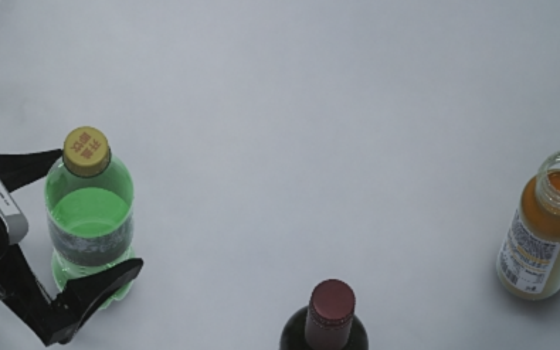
From the camera, how far is the spot at <282, 169>? Reply in plain English. -> Looks like 1.87 meters.
Please tell me the depth of the spot at <142, 176> as seen from the camera. Reply in plain English. -> Depth: 1.86 meters.
If I drew a straight line from the spot at <210, 206> to the spot at <505, 157>, how long would it be? Reply in plain English. -> Somewhere around 0.23 meters.
Estimate how far from the lens the spot at <234, 106> is. Reply in plain English. -> Its depth is about 1.88 meters.
Let me know the depth of the spot at <210, 206>. Reply in plain English. -> The camera is 1.85 meters from the spot at <210, 206>.
What's the distance to the spot at <550, 301> from the camera position? Reply in plain English. -> Depth: 1.83 meters.
So how far away from us is the spot at <397, 254> in this picture? Reply in plain English. -> That's 1.84 meters.
